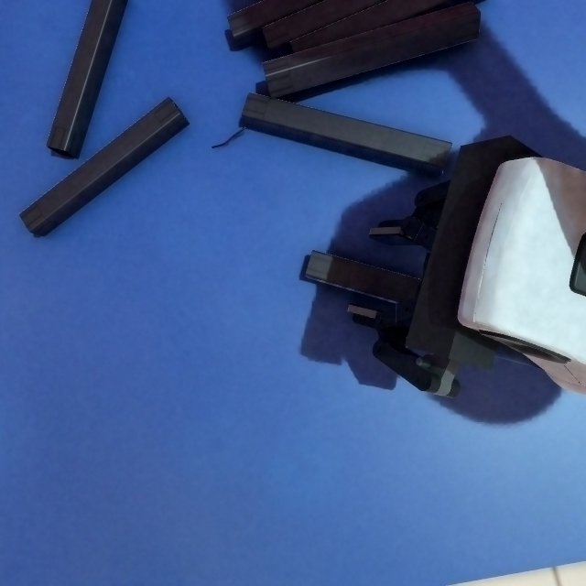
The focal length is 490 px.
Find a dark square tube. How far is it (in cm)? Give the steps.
Position in the image: (358, 272)
Endpoints: (358, 292), (366, 264)
Span in the image = √((366 - 358)² + (292 - 264)²) = 29 px
Real span ≈ 2.3 cm
Distance from the camera = focal length · real span / span in the image = 490 · 2.3 / 29 = 38.9 cm
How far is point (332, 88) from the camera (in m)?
0.409
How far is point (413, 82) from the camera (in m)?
0.397
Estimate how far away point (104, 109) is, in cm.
44.6
